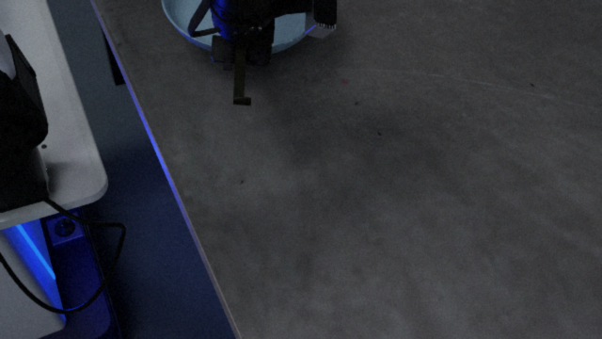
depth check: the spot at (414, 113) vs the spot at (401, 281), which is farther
spot at (414, 113)

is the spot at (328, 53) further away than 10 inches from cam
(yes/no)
yes

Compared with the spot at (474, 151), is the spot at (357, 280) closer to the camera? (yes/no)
yes

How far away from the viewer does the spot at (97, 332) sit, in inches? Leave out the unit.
41

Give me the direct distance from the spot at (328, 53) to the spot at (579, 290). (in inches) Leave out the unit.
16

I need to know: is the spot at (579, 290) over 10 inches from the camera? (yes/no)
yes

